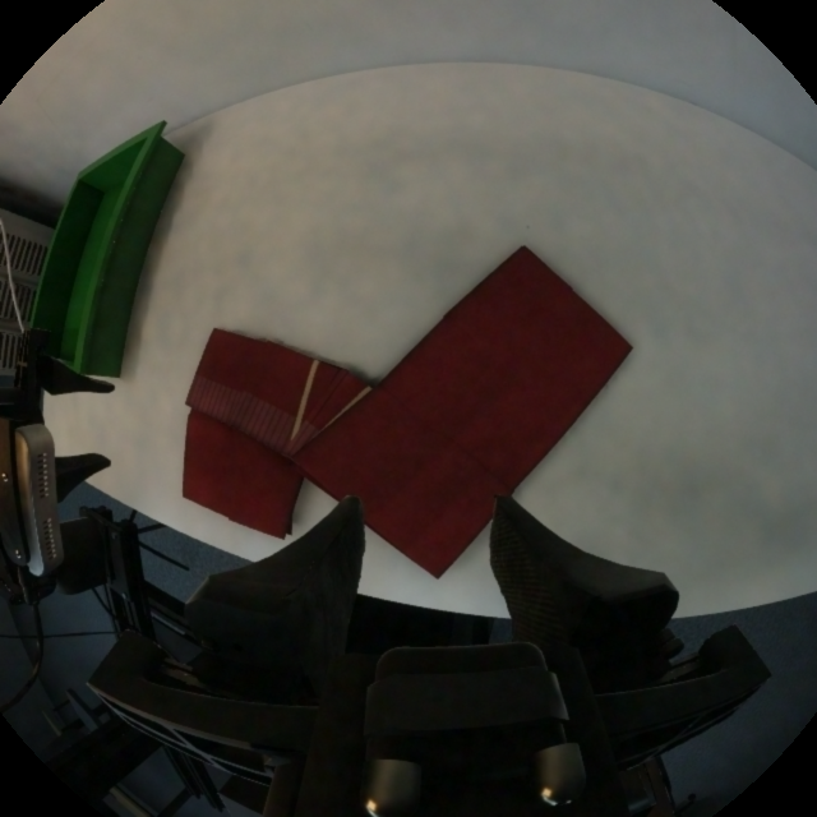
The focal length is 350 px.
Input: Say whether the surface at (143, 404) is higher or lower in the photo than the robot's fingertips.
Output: higher
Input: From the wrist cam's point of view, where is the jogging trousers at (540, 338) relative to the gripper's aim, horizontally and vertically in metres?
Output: right: 0.085 meters / up: 0.050 meters
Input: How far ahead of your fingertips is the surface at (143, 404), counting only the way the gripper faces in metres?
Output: 0.210 meters
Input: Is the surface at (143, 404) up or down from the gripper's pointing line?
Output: down
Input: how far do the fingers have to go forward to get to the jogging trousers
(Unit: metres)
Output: 0.149 meters
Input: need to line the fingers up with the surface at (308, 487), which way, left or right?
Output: left
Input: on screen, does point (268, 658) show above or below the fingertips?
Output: below
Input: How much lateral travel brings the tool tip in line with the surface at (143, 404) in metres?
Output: left: 0.336 meters
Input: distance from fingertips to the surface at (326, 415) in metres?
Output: 0.167 meters
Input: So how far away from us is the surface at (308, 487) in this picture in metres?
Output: 0.292 meters
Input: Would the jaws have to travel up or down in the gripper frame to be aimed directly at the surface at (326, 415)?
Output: down
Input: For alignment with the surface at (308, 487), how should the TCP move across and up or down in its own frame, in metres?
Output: left: 0.101 meters / down: 0.079 meters
